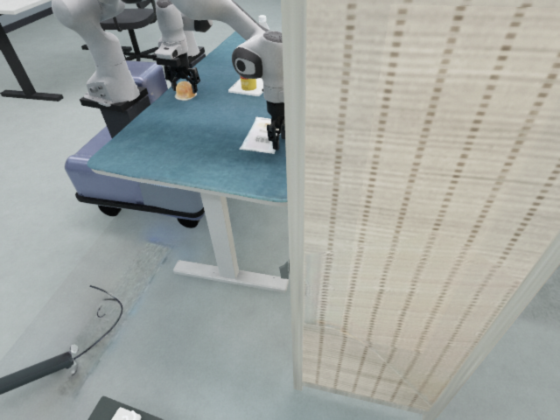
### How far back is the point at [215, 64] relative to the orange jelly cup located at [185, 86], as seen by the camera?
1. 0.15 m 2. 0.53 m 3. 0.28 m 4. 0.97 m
3.

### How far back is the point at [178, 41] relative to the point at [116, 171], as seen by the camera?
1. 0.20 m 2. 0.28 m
1.

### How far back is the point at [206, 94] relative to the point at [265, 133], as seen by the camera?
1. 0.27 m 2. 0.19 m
1.

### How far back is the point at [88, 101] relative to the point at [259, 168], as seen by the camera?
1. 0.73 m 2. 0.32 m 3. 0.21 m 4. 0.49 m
2.

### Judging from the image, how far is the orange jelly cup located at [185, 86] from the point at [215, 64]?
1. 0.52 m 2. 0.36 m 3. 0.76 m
2.

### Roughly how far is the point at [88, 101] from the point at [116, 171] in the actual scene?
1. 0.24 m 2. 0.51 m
2.

